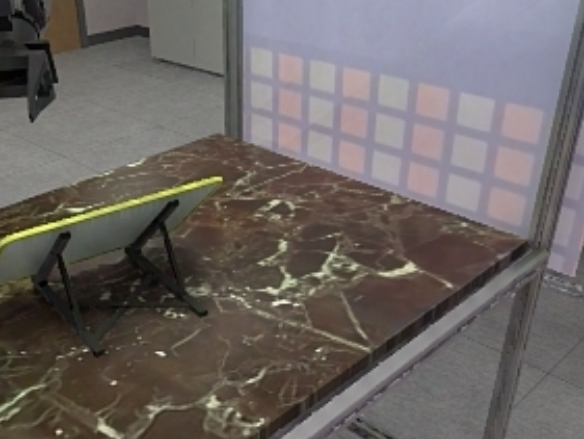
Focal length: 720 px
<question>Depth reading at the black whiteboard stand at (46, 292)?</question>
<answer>958 mm.</answer>
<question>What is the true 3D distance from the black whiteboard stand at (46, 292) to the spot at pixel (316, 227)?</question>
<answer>441 mm.</answer>
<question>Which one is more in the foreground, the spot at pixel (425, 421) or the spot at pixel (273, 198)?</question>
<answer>The spot at pixel (273, 198).</answer>
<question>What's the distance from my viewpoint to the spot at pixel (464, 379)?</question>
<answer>2021 mm.</answer>
